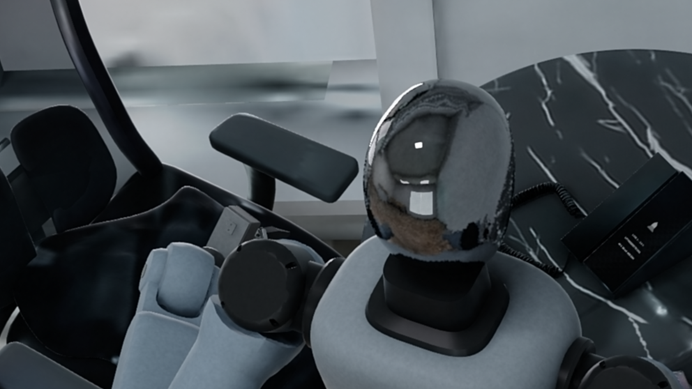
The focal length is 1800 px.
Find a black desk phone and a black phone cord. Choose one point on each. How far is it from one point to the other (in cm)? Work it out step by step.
Black desk phone: pixel (631, 265), depth ≈ 252.6 cm
Black phone cord: pixel (547, 189), depth ≈ 267.1 cm
Difference in the image plane ≈ 14.6 cm
Depth difference = 267.1 − 252.6 = 14.5 cm
Straight-line distance = √(difference in the image plane² + depth difference²) = √(14.6² + 14.5²) = 20.6 cm
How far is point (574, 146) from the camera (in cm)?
273.9
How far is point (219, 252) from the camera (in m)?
2.26
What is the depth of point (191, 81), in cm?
366.5
